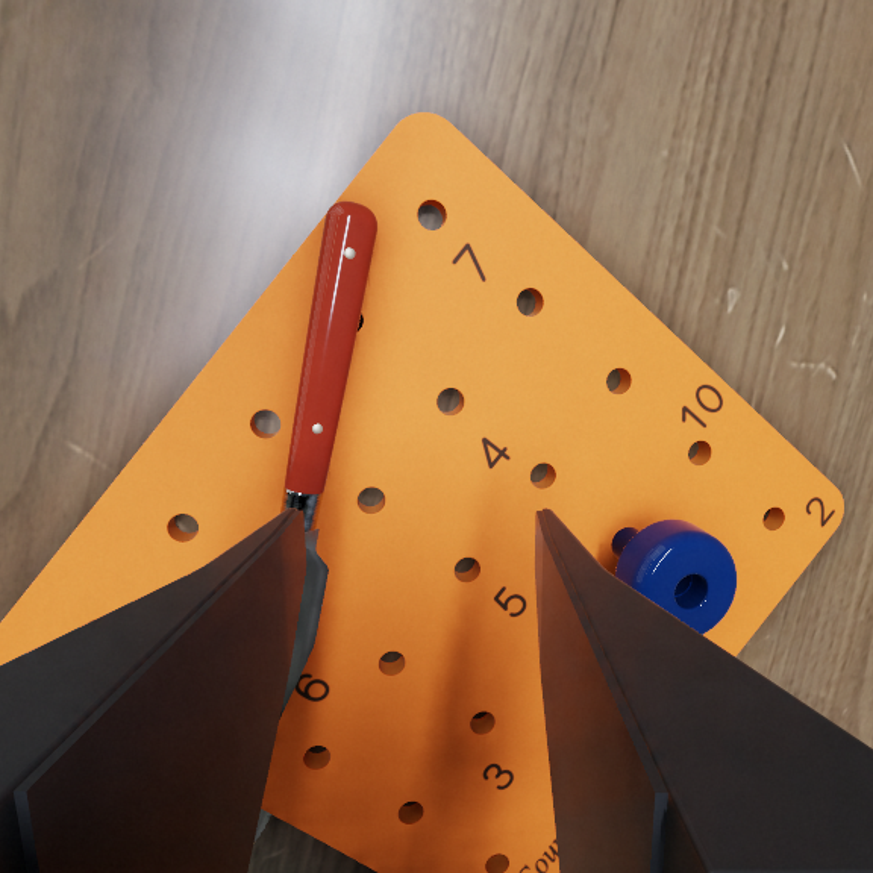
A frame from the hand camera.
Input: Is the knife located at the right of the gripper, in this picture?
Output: Nope.
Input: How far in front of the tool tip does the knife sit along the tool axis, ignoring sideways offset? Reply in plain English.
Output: Along the tool axis, the knife sits beyond the tool tip by 3.0 inches.
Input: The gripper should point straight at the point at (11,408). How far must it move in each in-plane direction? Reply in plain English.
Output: Lining the jaws up with the point at (11,408) requires a translation of 4.9 inches left and 0.5 inches up.
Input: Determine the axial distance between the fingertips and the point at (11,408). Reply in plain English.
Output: In the gripper's forward direction, the gap from the tips to the point at (11,408) measures 3.0 inches.
